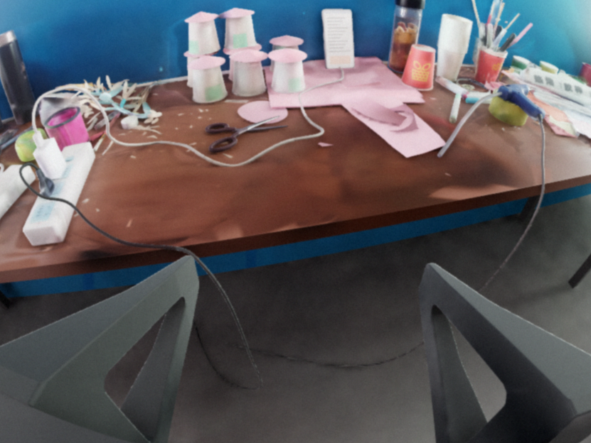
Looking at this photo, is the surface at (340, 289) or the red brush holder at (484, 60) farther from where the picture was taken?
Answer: surface at (340, 289)
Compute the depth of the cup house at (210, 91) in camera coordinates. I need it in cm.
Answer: 60.1
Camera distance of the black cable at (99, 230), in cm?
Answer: 35.3
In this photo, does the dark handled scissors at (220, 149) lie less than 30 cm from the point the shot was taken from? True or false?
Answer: False.
